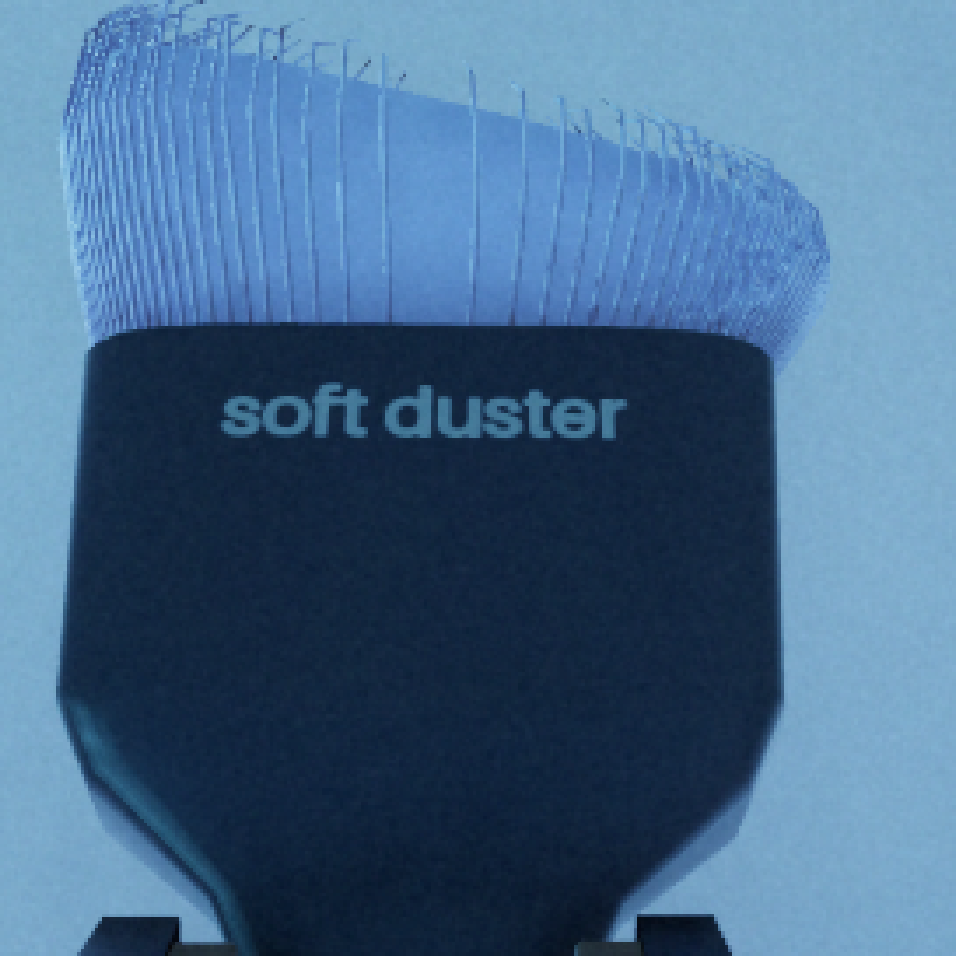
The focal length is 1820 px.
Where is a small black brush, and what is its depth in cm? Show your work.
Pixel: (355, 618)
Opposite edges: (84, 779), (759, 784)
Span in the image = sqrt((759 - 84)**2 + (784 - 779)**2) = 675 px
Actual span ~ 3.6 cm
Distance from the camera = focal length * actual span / span in the image = 1820 * 3.6 / 675 = 9.7 cm
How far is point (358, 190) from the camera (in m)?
0.120
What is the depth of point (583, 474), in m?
0.107
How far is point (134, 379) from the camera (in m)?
0.111
